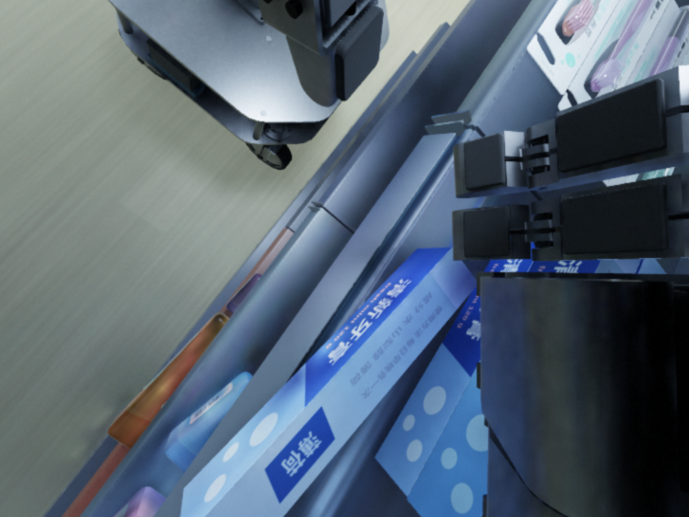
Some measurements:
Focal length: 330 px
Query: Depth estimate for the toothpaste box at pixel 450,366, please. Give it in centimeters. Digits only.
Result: 20.9
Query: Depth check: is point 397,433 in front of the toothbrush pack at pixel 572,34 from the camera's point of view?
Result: Yes
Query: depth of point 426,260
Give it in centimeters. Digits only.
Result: 20.0
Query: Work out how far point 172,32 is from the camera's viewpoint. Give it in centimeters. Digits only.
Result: 69.6
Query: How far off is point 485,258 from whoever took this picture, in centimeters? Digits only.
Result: 14.0
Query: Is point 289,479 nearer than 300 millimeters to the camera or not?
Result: Yes
